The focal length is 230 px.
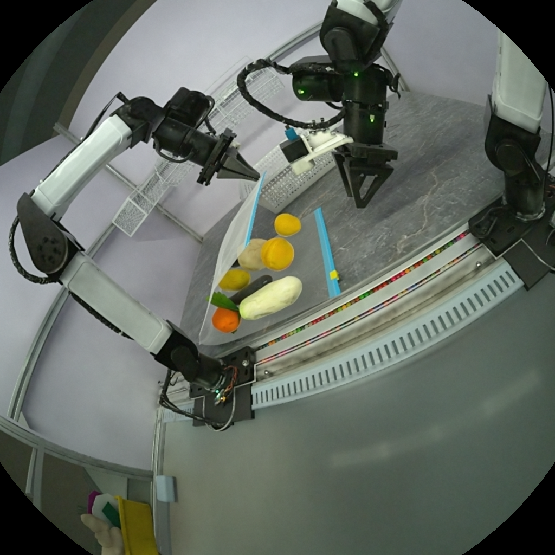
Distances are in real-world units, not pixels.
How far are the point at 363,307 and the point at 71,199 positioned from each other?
472mm

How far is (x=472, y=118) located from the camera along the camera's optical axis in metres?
0.305

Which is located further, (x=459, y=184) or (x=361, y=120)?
(x=459, y=184)

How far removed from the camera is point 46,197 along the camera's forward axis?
0.622ft

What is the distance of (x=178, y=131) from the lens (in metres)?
0.301

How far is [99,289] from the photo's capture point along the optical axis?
0.265 meters

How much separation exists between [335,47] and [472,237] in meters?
0.292

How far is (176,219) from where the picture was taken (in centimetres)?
101.0

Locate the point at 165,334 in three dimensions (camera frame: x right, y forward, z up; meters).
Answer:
(-0.177, 0.327, -0.090)

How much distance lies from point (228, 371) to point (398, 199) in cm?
44.8

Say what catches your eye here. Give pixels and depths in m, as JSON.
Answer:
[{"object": "mesh basket", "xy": [134, 203], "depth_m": 0.646}, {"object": "pale elongated vegetable", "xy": [273, 298], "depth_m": 0.364}, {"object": "orange fruit", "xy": [226, 322], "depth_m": 0.420}, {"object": "small pale blue block", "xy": [166, 495], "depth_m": 0.285}, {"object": "yellow lemon", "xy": [285, 225], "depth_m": 0.486}, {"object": "white wire basket", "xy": [225, 110], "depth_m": 0.674}]

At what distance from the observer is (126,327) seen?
29.4 centimetres

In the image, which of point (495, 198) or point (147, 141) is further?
point (147, 141)

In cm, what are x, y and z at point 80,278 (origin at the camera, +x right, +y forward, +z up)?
(-27.8, 24.1, -0.1)

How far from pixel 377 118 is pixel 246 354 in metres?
0.426

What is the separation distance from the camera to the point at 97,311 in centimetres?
27.9

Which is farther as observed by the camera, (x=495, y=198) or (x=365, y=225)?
(x=365, y=225)

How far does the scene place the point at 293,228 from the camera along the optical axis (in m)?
0.491
